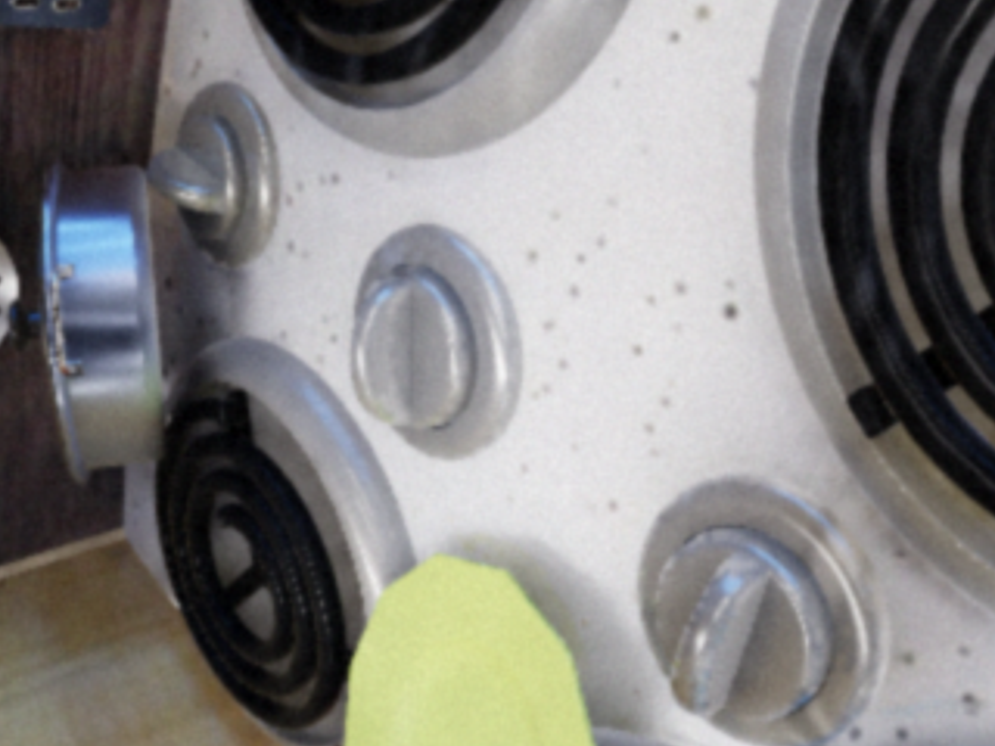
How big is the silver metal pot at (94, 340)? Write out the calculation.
Real size: about 8.4 cm
Opposite edges: (90, 167), (113, 466)
Apparent size = sqrt((113 - 90)^2 + (466 - 167)^2) = 300 px
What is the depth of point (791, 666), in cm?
17.0
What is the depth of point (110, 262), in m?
0.248
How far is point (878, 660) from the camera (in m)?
0.164
